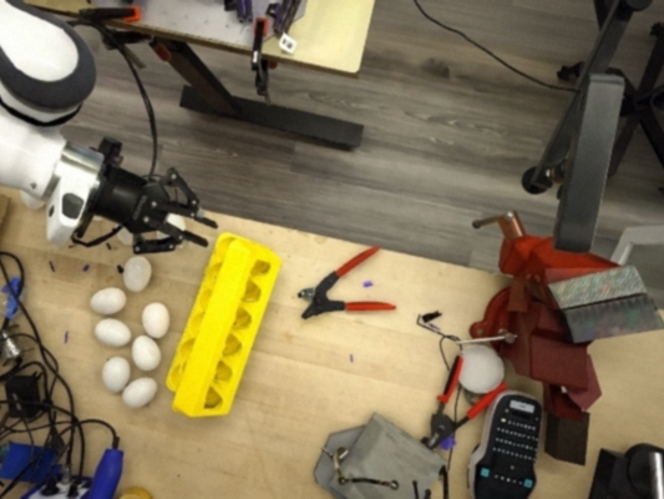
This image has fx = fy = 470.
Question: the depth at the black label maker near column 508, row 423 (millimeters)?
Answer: 794 mm

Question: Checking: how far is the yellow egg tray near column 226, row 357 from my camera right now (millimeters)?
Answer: 787 mm

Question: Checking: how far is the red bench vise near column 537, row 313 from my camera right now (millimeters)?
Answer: 703 mm

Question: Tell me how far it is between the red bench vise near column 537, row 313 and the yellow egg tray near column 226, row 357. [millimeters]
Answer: 493 mm

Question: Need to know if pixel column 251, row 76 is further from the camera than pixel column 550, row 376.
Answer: Yes

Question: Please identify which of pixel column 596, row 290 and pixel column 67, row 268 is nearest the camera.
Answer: Pixel column 596, row 290

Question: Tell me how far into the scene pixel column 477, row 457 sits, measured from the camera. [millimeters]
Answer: 801 mm

